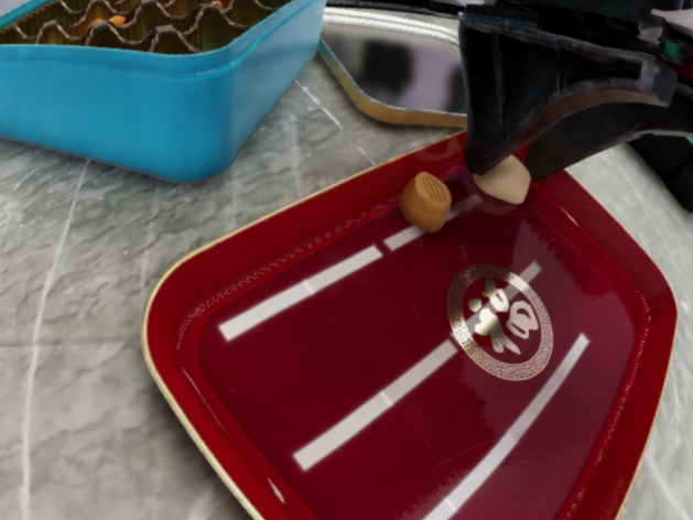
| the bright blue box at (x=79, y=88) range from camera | 12.0 centimetres |
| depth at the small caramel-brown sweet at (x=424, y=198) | 15.9 centimetres |
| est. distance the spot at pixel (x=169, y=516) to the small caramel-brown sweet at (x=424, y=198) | 15.1 centimetres |
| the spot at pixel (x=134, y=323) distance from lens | 11.5 centimetres |
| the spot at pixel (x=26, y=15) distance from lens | 14.6 centimetres |
